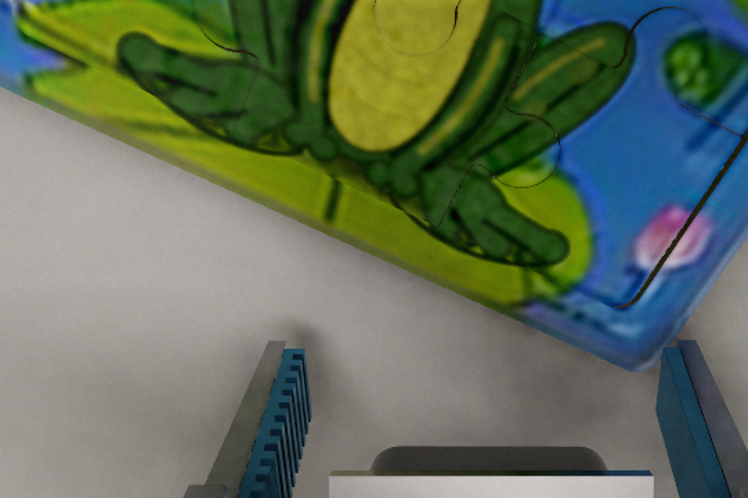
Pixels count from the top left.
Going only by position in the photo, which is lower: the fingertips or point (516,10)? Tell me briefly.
In the photo, the fingertips appear lower than point (516,10).

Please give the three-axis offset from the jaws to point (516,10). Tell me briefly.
The fingertips need to go 0.6 centimeters to the right, 6.9 centimeters up and 1.1 centimeters forward.

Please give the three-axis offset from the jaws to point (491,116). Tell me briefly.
The fingertips need to go 0.2 centimeters to the right, 5.0 centimeters up and 1.1 centimeters forward.

